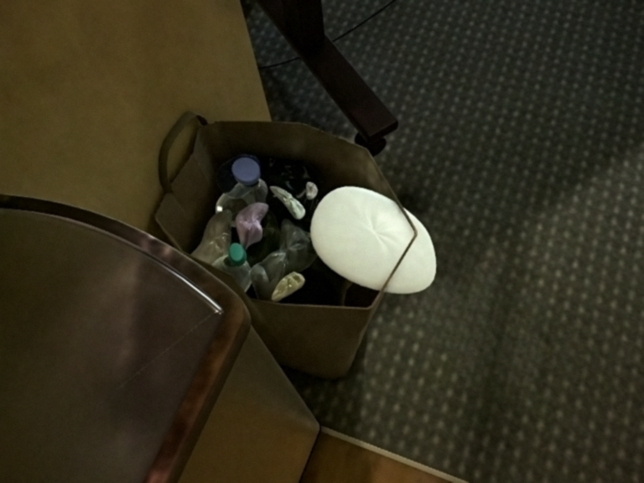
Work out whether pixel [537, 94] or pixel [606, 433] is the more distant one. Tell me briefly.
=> Pixel [537, 94] is deeper.
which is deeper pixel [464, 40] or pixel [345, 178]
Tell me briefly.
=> I'd go with pixel [464, 40].
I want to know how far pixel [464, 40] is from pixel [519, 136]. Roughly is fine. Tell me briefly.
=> My estimate is 28 cm.
